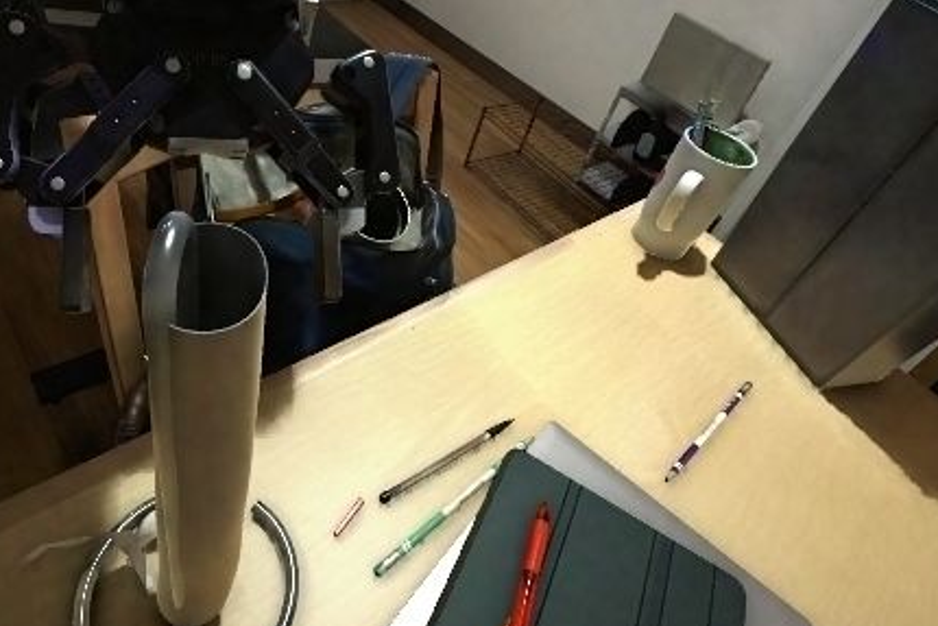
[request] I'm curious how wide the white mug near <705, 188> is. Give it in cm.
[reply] 8.0 cm
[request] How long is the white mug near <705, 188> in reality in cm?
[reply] 16.9 cm
